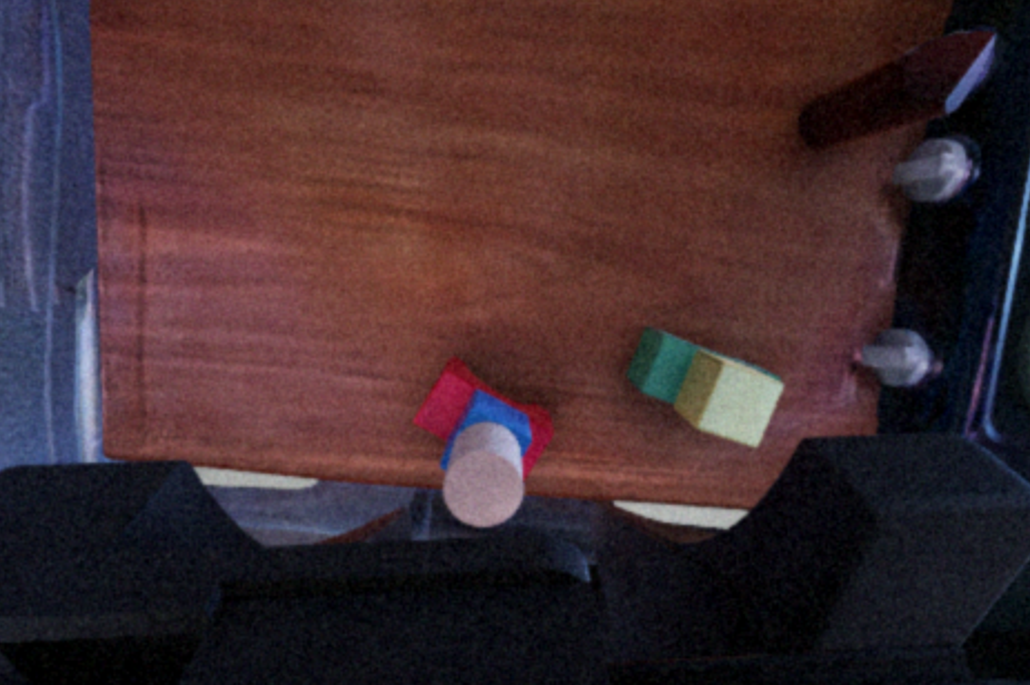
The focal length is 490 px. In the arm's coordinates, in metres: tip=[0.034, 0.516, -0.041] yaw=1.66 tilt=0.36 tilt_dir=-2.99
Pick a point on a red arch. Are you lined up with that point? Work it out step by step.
Red arch: at (437, 410)
Spot straight below the gripper: (500, 489)
Gap right in the image ≈ -0.030 m
Gap up in the image ≈ 0.009 m
Image right, in the arm's axes = (cos(yaw), sin(yaw)) = (cos(1.66), sin(1.66)) = (-0.089, 0.996)
Image up, in the arm's axes = (-sin(yaw), cos(yaw)) = (-0.996, -0.089)
Move = gap right × image right + gap up × image up = -0.030 × (-0.089, 0.996) + 0.009 × (-0.996, -0.089) = (-0.006, -0.031) m
New position = tip + move = (0.034, 0.516) + (-0.006, -0.031) = (0.028, 0.485) m
Distance to move = √((-0.006)² + (-0.031)²) = 0.032 m
Lined up (within 0.02 m)? 0.032 ≥ 0.02, so no
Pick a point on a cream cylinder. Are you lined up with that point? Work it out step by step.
Cream cylinder: at (474, 450)
Spot straight below the gripper: (500, 489)
Gap right in the image ≈ -0.009 m
Gap up in the image ≈ 0.014 m
Image right, in the arm's axes = (cos(yaw), sin(yaw)) = (cos(1.66), sin(1.66)) = (-0.089, 0.996)
Image up, in the arm's axes = (-sin(yaw), cos(yaw)) = (-0.996, -0.089)
Move = gap right × image right + gap up × image up = -0.009 × (-0.089, 0.996) + 0.014 × (-0.996, -0.089) = (-0.013, -0.010) m
New position = tip + move = (0.034, 0.516) + (-0.013, -0.010) = (0.021, 0.506) m
Distance to move = √((-0.013)² + (-0.010)²) = 0.016 m
Lined up (within 0.02 m)? 0.016 < 0.02, so yes
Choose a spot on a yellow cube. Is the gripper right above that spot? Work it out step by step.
Yellow cube: at (719, 412)
Spot straight below the gripper: (500, 489)
Gap right in the image ≈ 0.092 m
Gap up in the image ≈ 0.015 m
Image right, in the arm's axes = (cos(yaw), sin(yaw)) = (cos(1.66), sin(1.66)) = (-0.089, 0.996)
Image up, in the arm's axes = (-sin(yaw), cos(yaw)) = (-0.996, -0.089)
Move = gap right × image right + gap up × image up = 0.092 × (-0.089, 0.996) + 0.015 × (-0.996, -0.089) = (-0.023, 0.090) m
New position = tip + move = (0.034, 0.516) + (-0.023, 0.090) = (0.011, 0.606) m
Distance to move = √((-0.023)² + 0.090²) = 0.093 m
Lined up (within 0.02 m)? 0.093 ≥ 0.02, so no
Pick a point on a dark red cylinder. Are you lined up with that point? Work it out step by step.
Dark red cylinder: at (848, 118)
Spot straight below the gripper: (500, 489)
Gap right in the image ≈ 0.154 m
Gap up in the image ≈ 0.139 m
Image right, in the arm's axes = (cos(yaw), sin(yaw)) = (cos(1.66), sin(1.66)) = (-0.089, 0.996)
Image up, in the arm's axes = (-sin(yaw), cos(yaw)) = (-0.996, -0.089)
Move = gap right × image right + gap up × image up = 0.154 × (-0.089, 0.996) + 0.139 × (-0.996, -0.089) = (-0.152, 0.141) m
New position = tip + move = (0.034, 0.516) + (-0.152, 0.141) = (-0.118, 0.657) m
Distance to move = √((-0.152)² + 0.141²) = 0.207 m
Lined up (within 0.02 m)? 0.207 ≥ 0.02, so no
